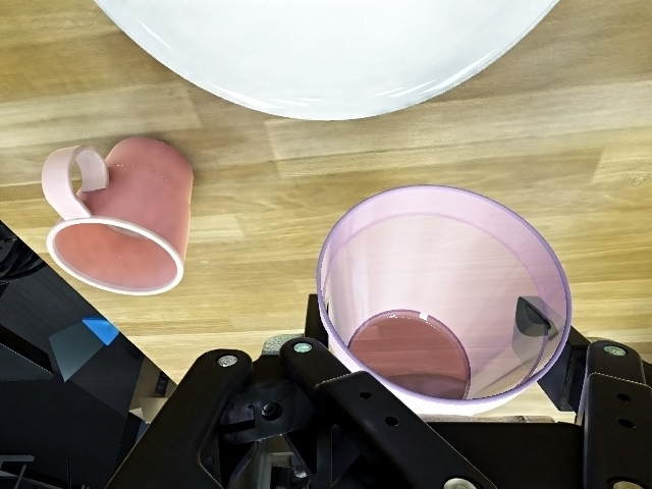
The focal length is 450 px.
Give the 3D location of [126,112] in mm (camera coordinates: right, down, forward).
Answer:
(-102, -67, 230)

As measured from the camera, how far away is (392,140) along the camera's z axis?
0.239 meters

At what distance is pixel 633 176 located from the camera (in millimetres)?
254

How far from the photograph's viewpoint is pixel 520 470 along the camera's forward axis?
0.080 m

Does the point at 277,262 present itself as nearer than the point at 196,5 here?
No

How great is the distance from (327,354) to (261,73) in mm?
108

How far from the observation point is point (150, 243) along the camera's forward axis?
0.846ft

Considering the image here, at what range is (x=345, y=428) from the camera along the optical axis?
8.6 cm

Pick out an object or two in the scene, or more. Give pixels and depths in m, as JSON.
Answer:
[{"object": "purple cup", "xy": [428, 296], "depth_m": 0.201}, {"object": "pink mug", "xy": [146, 212], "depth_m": 0.207}]

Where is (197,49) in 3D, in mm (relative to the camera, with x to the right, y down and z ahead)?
(-45, -68, 158)

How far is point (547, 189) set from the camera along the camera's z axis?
265 mm

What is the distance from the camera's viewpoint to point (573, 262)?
1.049ft

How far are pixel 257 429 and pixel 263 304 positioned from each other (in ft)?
0.875

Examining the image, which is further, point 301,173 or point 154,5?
point 301,173

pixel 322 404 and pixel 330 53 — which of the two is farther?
pixel 330 53

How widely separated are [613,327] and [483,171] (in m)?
0.241

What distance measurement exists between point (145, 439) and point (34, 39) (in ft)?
0.651

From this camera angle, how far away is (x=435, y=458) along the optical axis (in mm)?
73
